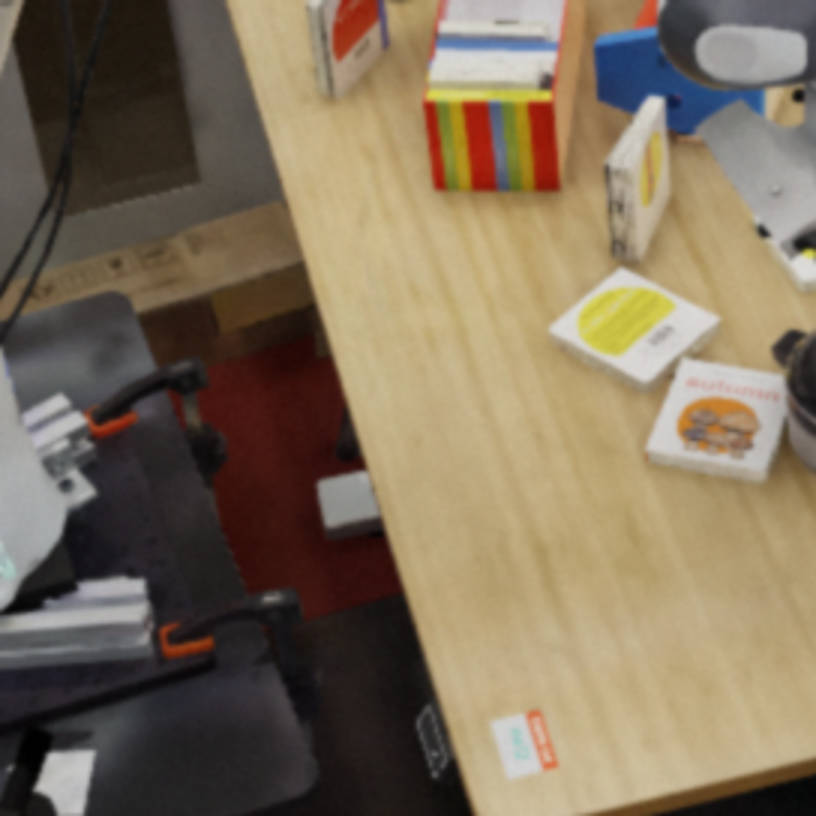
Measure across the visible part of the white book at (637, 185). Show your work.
Actual span ≈ 11.9 cm
Edge pixels: (637, 111), (637, 263)
Span in the image = 263 - 111 = 152 px
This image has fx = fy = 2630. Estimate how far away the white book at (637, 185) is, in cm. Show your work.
Depth = focal length · actual span / span in the image = 2630 · 11.9 / 152 = 205.9 cm
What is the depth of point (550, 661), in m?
1.798
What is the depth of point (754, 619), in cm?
181.2
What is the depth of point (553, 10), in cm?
232.1
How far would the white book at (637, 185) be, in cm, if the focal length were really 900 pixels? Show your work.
Depth = focal length · actual span / span in the image = 900 · 11.9 / 152 = 70.5 cm
